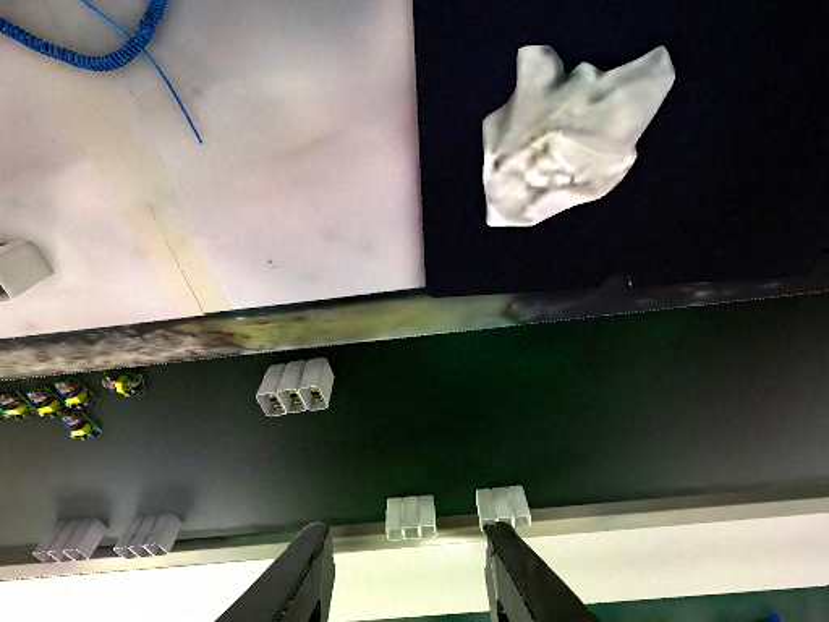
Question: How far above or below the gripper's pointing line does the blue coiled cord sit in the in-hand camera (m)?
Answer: up: 0.20 m

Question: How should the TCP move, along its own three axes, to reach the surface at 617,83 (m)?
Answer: right: 0.15 m, up: 0.17 m and forward: 0.24 m

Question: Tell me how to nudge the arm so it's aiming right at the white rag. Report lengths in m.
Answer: right: 0.10 m and up: 0.14 m

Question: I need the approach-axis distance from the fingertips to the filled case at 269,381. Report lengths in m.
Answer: 0.33 m

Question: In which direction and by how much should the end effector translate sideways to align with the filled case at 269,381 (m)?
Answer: left: 0.16 m

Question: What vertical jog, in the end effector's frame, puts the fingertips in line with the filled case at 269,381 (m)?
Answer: down: 0.11 m

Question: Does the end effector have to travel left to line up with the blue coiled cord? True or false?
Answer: true

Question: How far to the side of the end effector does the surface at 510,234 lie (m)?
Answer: right: 0.09 m

